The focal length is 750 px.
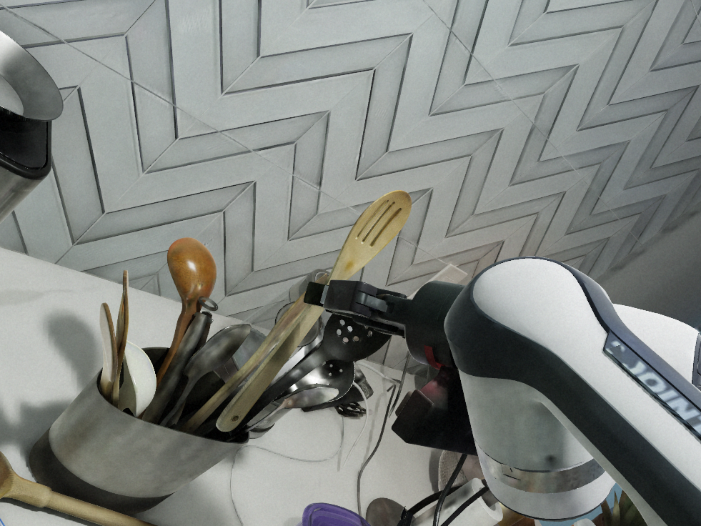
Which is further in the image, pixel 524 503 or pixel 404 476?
pixel 404 476

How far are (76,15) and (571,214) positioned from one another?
1064 millimetres

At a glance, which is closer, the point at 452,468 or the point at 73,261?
the point at 73,261

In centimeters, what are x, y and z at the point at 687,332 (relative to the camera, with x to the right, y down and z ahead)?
(23.1, 4.8, 51.5)

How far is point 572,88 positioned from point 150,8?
702 mm

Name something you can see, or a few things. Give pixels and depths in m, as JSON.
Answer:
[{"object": "wooden utensil", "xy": [207, 408], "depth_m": 0.838}, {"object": "light wooden spoon", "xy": [397, 207], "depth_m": 0.736}]

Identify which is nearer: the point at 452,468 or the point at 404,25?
the point at 404,25

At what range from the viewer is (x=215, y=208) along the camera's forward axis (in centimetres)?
108.8

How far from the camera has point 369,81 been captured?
1.02 metres

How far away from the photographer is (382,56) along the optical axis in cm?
99.7

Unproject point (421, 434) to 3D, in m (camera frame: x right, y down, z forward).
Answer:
(0.055, 0.133, 0.585)

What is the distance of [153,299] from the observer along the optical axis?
1169mm

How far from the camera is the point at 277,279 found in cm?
128.5

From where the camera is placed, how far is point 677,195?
1.67 metres

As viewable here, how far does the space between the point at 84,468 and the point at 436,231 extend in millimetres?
790

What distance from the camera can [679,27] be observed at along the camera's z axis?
1211 millimetres

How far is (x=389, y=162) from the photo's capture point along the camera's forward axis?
1171 mm

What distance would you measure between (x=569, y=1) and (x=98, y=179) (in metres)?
0.69
